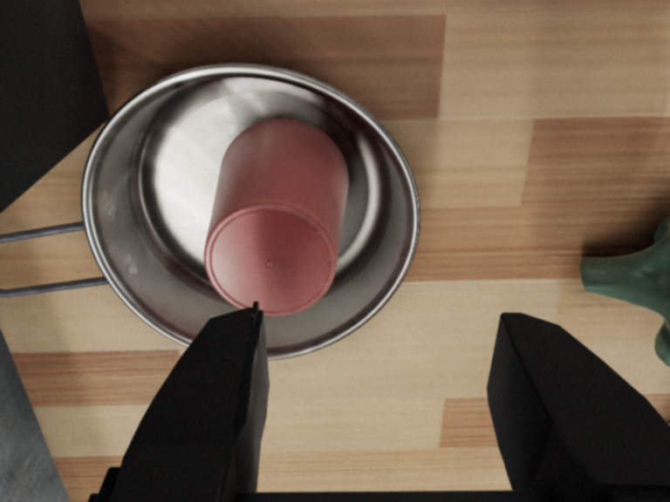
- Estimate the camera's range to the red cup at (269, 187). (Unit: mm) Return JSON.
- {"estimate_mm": 130}
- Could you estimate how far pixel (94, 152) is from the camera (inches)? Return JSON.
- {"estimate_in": 5.6}
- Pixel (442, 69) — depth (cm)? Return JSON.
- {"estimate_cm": 16.3}
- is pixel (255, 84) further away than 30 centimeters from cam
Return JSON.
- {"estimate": false}
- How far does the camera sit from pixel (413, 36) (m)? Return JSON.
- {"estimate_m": 0.158}
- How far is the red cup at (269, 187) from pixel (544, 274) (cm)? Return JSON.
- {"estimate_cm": 12.0}
